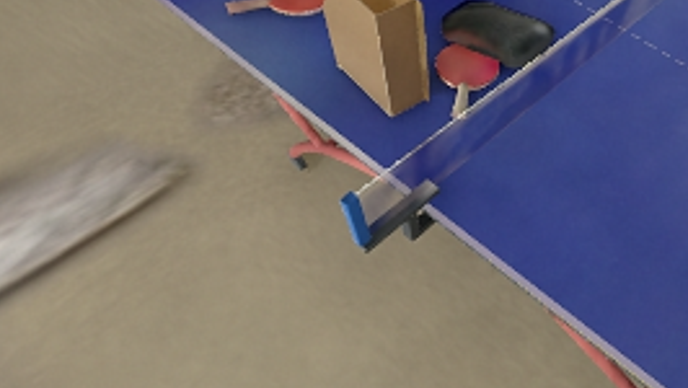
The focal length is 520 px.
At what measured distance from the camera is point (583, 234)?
3.113 feet

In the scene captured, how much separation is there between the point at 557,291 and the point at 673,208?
0.329m

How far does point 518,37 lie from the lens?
126.6cm

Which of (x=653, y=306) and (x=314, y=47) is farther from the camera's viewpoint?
(x=314, y=47)

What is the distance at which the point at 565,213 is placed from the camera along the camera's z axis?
984mm

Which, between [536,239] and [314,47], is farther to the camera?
[314,47]

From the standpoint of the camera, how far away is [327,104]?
4.126 feet

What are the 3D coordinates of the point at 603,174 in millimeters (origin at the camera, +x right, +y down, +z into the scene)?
(538, -50, 1021)

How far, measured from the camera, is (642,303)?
84.0cm

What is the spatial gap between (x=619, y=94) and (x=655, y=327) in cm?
60.1

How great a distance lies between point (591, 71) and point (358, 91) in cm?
56.1

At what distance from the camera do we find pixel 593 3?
4.416 feet

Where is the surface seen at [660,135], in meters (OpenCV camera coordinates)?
(0.701, -0.145, 1.053)

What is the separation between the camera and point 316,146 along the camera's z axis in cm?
179.0

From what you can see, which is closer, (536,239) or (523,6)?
(536,239)

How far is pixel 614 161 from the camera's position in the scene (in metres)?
1.035

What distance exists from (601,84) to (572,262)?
0.513 m
